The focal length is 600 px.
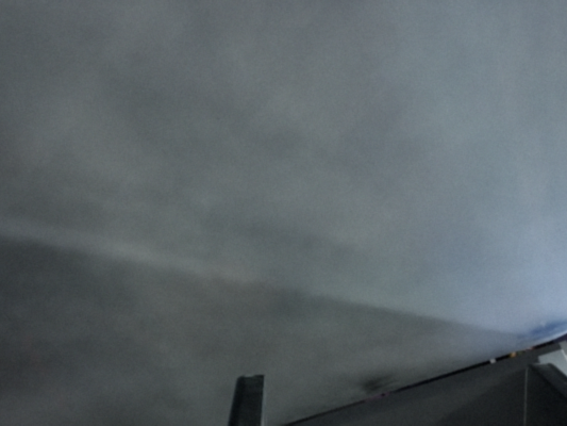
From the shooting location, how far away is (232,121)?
0.418 feet

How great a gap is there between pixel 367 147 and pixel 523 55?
38 millimetres

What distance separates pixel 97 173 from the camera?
13.4 cm

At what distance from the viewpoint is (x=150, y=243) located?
6.05 inches

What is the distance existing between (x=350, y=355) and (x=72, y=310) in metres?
0.09

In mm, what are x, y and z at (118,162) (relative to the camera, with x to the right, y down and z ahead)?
(-36, -11, 133)

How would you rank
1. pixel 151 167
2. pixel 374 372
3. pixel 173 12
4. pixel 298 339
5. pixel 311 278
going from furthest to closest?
pixel 374 372 → pixel 298 339 → pixel 311 278 → pixel 151 167 → pixel 173 12

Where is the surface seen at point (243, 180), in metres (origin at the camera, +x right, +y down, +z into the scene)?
(-0.009, -0.008, 0.140)

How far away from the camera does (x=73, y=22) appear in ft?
0.35

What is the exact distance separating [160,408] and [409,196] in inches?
5.13

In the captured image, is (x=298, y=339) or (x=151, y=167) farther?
(x=298, y=339)

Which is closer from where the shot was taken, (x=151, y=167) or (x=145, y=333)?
(x=151, y=167)

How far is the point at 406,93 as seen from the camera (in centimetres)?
12.6

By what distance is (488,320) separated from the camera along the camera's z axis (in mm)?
199

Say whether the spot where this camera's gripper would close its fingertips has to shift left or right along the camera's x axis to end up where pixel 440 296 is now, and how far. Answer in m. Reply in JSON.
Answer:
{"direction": "right", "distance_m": 0.020}

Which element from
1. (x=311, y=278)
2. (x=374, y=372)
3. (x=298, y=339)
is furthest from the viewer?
(x=374, y=372)

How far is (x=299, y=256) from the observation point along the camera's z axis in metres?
0.16

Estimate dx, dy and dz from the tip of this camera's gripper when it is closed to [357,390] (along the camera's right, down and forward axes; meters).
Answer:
(-0.001, 0.019, 0.063)

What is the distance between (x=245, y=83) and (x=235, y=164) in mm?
22

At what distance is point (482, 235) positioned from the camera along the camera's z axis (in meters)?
0.17

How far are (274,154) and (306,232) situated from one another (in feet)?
0.10

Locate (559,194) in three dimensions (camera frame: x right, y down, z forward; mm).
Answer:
(72, -5, 155)

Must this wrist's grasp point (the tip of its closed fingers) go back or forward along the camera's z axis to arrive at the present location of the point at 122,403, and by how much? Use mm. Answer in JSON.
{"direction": "forward", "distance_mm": 51}

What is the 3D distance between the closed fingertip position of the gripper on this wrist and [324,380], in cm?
5.8

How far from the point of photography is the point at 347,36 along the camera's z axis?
0.377 feet

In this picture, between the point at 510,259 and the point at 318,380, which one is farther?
the point at 318,380

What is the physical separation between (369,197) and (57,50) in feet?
0.26
